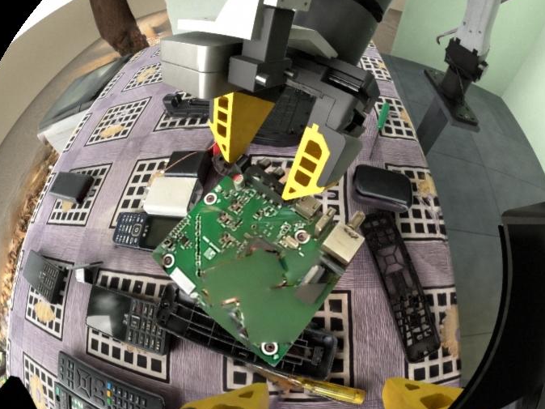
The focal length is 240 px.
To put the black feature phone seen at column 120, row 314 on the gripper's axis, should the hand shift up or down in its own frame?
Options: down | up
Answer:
down
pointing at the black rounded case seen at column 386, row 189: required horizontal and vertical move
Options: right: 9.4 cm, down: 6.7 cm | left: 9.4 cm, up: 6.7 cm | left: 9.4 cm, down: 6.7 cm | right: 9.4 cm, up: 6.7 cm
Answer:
right: 9.4 cm, up: 6.7 cm
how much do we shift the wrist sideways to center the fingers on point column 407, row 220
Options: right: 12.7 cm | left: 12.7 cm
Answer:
right: 12.7 cm
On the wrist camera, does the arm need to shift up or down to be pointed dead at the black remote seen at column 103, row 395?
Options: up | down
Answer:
down
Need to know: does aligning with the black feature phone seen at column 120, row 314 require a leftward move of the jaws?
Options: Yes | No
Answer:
Yes
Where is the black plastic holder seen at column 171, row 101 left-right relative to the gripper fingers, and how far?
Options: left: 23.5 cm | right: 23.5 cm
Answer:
left: 23.5 cm
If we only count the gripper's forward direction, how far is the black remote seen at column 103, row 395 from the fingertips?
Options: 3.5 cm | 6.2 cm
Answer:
3.5 cm
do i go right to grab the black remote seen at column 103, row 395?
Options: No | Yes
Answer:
No
